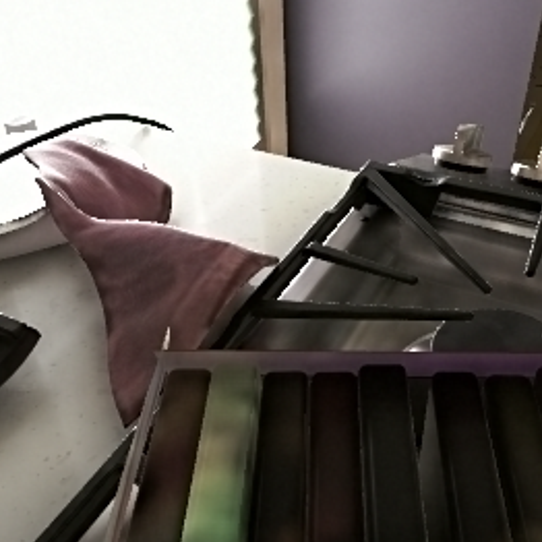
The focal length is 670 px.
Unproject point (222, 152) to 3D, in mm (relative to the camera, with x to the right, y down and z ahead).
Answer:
(-45, -112, 656)

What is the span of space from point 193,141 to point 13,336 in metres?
0.327

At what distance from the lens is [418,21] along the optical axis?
1.651m

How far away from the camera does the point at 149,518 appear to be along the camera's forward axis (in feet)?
0.493

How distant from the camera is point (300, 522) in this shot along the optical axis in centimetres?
14.8

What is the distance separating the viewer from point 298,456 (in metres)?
0.163

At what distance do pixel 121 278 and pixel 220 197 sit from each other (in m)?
0.206

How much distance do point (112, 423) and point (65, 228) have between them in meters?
0.120

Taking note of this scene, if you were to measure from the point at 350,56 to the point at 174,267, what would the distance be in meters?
1.533

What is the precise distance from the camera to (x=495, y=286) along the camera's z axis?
51.8 centimetres

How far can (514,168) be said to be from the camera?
54.8 cm

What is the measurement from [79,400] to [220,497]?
275mm

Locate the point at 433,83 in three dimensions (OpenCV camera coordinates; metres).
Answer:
(0.412, -0.470, 1.714)

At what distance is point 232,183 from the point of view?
60.7 centimetres

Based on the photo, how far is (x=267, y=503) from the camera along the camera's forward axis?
0.499 feet

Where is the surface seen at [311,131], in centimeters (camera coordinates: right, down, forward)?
(12.0, -40.0, 197.2)

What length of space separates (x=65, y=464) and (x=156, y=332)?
0.283 feet

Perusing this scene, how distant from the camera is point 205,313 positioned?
0.371m
